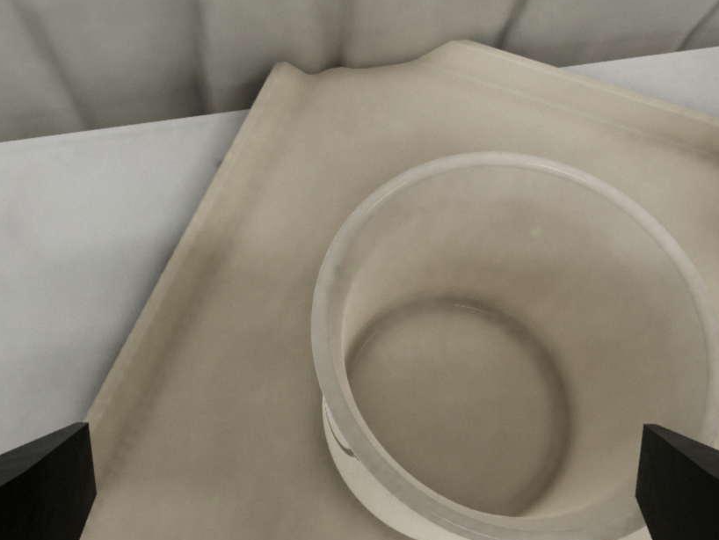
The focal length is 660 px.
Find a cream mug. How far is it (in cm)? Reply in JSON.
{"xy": [468, 292], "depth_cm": 19.6}
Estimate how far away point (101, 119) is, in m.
0.239
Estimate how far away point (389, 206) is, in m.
0.140
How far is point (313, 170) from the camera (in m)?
0.224
